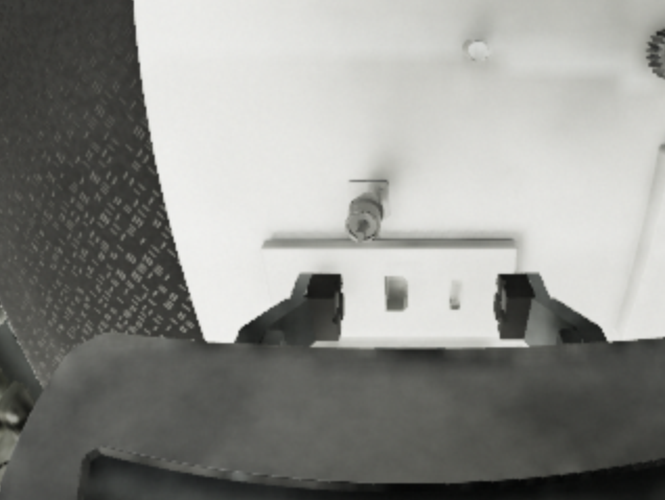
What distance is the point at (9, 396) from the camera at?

about 0.906 m

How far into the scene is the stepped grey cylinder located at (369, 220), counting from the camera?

about 0.167 m

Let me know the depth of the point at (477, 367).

about 0.092 m

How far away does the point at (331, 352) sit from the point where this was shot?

about 0.103 m

